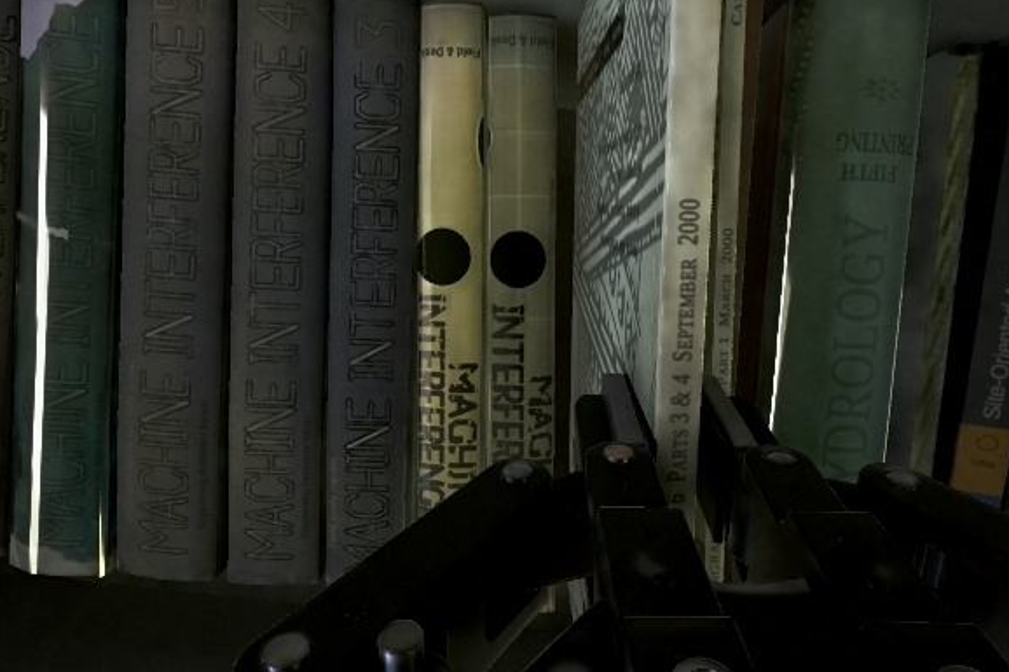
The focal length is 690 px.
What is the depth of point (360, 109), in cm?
27.6
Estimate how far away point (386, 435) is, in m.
0.290
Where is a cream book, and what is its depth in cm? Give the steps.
Position in the image: (528, 411)
Opposite edges: (487, 243), (554, 243)
Size in the image = 554 - 487 = 67 px
Physical size ≈ 2.8 cm
Distance = focal length × physical size / size in the image = 690 × 2.8 / 67 = 28.8 cm
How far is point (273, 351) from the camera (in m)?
0.285
